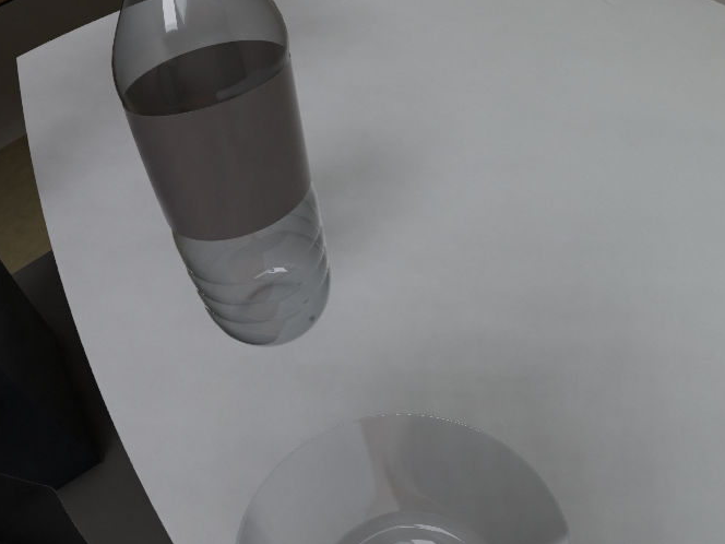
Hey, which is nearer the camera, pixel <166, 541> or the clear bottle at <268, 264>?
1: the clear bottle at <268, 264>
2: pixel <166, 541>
1: the clear bottle at <268, 264>

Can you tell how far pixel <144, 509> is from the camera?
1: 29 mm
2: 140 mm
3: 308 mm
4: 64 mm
3: 308 mm

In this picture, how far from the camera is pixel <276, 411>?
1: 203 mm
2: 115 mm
1: 203 mm

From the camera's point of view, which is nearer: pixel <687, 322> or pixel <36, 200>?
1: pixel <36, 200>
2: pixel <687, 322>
2: pixel <687, 322>

